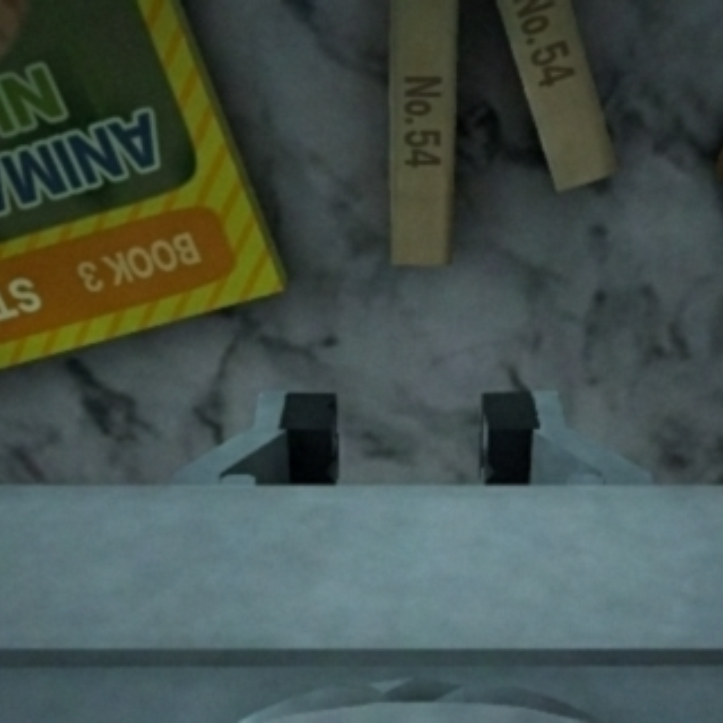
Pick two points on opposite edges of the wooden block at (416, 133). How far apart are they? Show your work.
Physical size ≈ 1.5 cm
Edges: (390, 133), (453, 133)
Size in pixels = 453 - 390 = 63 px
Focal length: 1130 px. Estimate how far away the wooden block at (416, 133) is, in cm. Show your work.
Distance = focal length * physical size / size in pixels = 1130 * 1.5 / 63 = 26.9 cm
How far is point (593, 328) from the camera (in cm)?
31.9
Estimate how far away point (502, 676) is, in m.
0.135
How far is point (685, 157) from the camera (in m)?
0.295
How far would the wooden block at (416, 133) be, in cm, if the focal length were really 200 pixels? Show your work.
Distance = focal length * physical size / size in pixels = 200 * 1.5 / 63 = 4.8 cm
